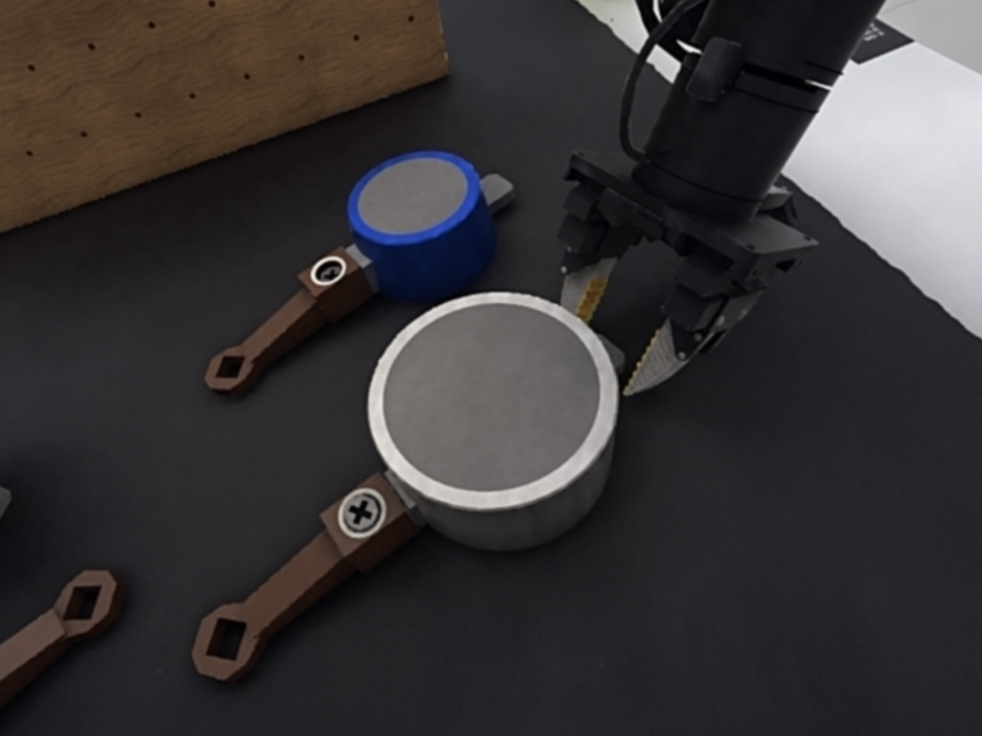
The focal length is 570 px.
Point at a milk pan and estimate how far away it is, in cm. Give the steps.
Pixel: (409, 238)
Endpoints: (347, 202), (495, 251)
Span in the image = √((495 − 347)² + (251 − 202)²) = 156 px
Actual span ≈ 10.5 cm
Distance = focal length × actual span / span in the image = 570 × 10.5 / 156 = 38.4 cm
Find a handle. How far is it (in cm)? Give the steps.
Pixel: (304, 584)
Endpoints: (196, 665), (399, 498)
Span in the image = √((399 − 196)² + (665 − 498)²) = 263 px
Actual span ≈ 12.6 cm
Distance = focal length × actual span / span in the image = 570 × 12.6 / 263 = 27.3 cm
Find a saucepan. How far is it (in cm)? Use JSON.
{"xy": [507, 420], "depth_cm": 25.7}
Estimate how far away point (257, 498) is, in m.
0.330
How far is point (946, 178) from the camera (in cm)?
38.1
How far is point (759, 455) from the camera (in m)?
0.285
